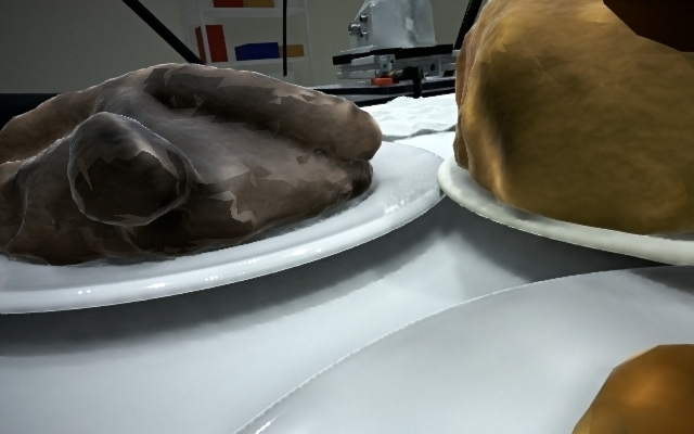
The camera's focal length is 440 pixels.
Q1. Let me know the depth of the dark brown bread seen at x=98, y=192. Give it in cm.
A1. 9.9

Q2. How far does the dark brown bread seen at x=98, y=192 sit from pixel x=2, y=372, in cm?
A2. 3.9

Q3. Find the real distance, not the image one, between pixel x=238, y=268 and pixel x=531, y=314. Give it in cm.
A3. 5.5

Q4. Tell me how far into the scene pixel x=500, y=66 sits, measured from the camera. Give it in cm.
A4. 8.6

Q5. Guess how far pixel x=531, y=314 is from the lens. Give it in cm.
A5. 6.7

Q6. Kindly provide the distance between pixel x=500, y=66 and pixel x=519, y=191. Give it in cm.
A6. 2.5

